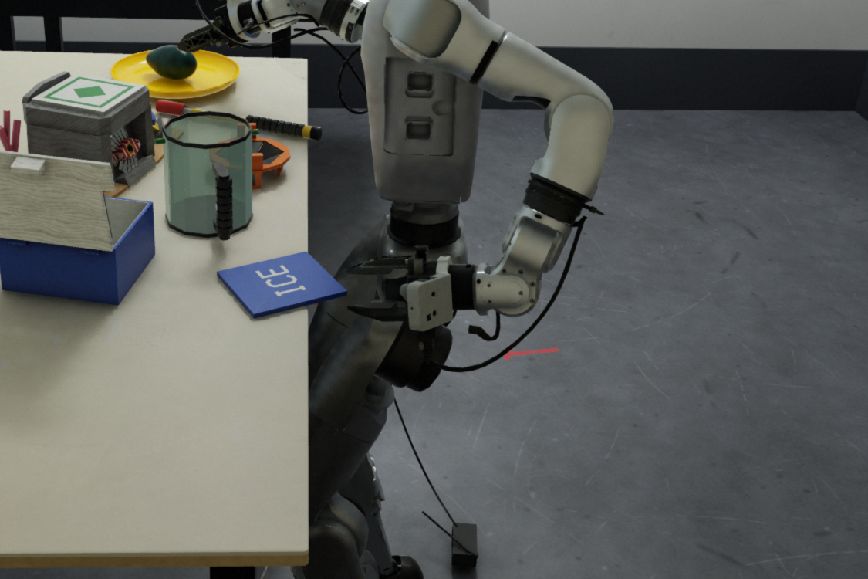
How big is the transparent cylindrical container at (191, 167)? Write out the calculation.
True size ~ 15.9 cm
Opposite edges: (200, 236), (208, 111)
Size in pixels = sqrt((208 - 200)**2 + (236 - 111)**2) = 125 px
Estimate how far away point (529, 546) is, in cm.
206.6
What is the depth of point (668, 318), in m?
2.791
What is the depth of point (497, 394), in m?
2.477
